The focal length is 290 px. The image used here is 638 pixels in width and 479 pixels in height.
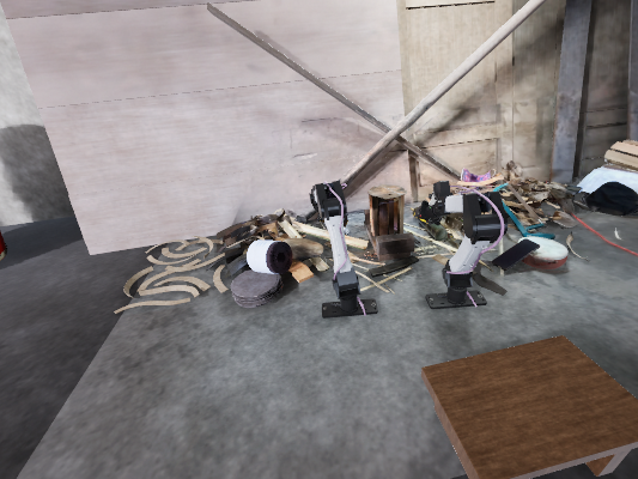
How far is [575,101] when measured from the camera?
5.560 ft

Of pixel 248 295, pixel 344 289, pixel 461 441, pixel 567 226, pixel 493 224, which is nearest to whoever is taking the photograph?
pixel 461 441

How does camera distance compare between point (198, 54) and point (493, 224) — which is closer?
point (493, 224)

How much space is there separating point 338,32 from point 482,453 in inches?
70.68

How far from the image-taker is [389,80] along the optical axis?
1.586 m

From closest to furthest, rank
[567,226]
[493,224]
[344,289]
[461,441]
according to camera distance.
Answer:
[461,441] → [493,224] → [344,289] → [567,226]

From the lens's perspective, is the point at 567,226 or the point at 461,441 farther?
the point at 567,226

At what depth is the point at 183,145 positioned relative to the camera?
1.565 meters

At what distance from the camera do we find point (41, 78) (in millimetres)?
1445

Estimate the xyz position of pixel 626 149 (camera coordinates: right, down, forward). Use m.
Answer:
(1.686, -0.496, 1.491)

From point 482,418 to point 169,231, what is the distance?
5.427 feet

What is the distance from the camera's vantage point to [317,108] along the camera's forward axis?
158.4 cm

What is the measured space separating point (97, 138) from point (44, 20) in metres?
0.533

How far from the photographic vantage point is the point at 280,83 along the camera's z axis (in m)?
1.541

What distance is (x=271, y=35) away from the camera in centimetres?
148.8

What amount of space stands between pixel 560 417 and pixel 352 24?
179.4cm

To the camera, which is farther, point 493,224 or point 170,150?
point 170,150

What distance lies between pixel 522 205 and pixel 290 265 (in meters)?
1.253

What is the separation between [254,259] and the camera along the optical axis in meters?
1.123

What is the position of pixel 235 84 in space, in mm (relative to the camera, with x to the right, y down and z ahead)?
(-435, -811, 1523)

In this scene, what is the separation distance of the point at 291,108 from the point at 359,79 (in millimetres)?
409

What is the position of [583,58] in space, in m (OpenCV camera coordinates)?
(1.592, -1.092, 1.650)

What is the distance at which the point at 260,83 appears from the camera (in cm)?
153.2
